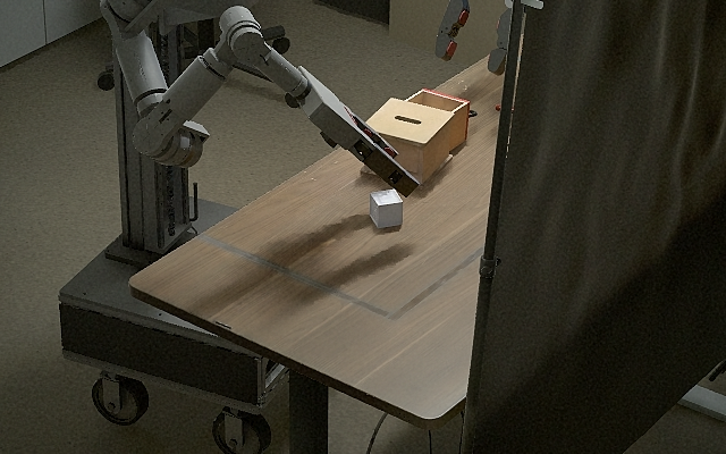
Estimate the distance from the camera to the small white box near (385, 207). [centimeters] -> 443cm
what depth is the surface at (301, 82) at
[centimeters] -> 424cm
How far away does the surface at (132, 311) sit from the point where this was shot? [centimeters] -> 501cm
